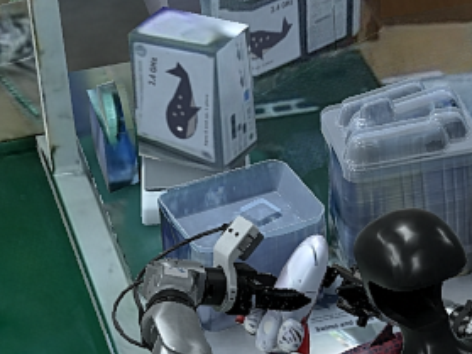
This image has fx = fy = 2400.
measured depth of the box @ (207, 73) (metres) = 3.62
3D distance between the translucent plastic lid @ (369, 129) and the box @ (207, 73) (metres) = 0.33
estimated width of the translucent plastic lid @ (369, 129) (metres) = 0.21
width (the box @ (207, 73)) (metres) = 0.18
